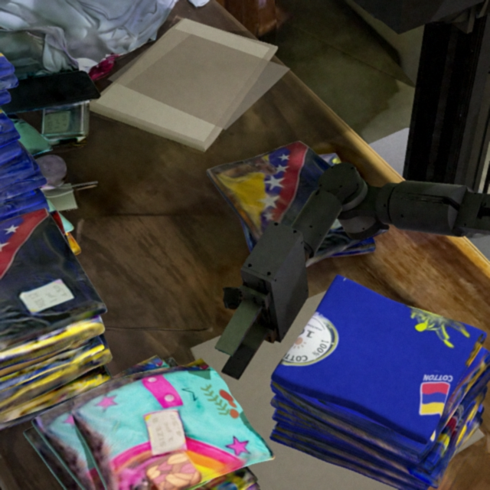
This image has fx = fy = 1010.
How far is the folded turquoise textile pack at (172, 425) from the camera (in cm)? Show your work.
Real size ~ 18.6 cm
Endpoints: (90, 454), (238, 403)
Size in the image = sqrt((238 - 90)**2 + (454 - 403)**2) = 157 px
Distance from the camera = focal length * real size / size in the image = 1010 * 18.6 / 157 = 119.7 cm
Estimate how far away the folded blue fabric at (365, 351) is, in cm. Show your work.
Real size ~ 19.0 cm
Endpoints: (304, 327), (455, 388)
Size in the image = sqrt((455 - 304)**2 + (388 - 327)**2) = 163 px
Distance from the camera = focal length * real size / size in the image = 1010 * 19.0 / 163 = 117.7 cm
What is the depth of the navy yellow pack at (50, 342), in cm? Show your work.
Real size ~ 2.4 cm
Endpoints: (47, 333), (53, 352)
Size in the image = sqrt((53 - 47)**2 + (352 - 333)**2) = 20 px
Distance from the camera = focal length * real size / size in the image = 1010 * 2.4 / 20 = 121.2 cm
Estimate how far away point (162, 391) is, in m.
1.189
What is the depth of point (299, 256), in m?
1.282
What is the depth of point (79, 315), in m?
1.176
